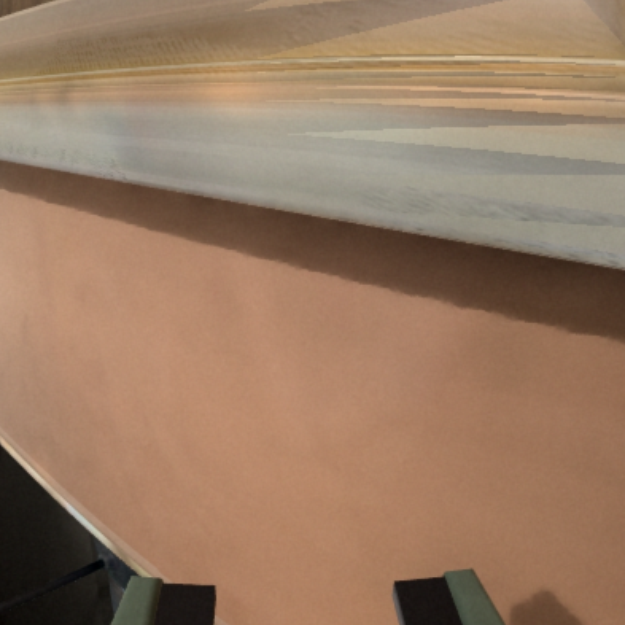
Question: what depth is pixel (463, 399) at
(a) 115 mm
(b) 56 mm
Answer: a

Question: Given 100 mm, is pixel (279, 215) nearer the camera than that?
(a) No
(b) Yes
Answer: a

Question: Quick one: depth of pixel (274, 236)?
(a) 135 mm
(b) 231 mm
Answer: a

Question: Is pixel (264, 427) in front of pixel (457, 134), as seen from the camera?
(a) No
(b) Yes
Answer: a

Question: What distance is there between pixel (264, 427) and pixel (11, 131)?
(a) 51 mm
(b) 435 mm
(c) 105 mm
(d) 213 mm
Answer: c

Question: does pixel (264, 260) exceed 200 mm in distance from the camera
(a) Yes
(b) No
Answer: b

Question: distance from camera to pixel (11, 131)?
(a) 521 mm
(b) 154 mm
(c) 283 mm
Answer: b

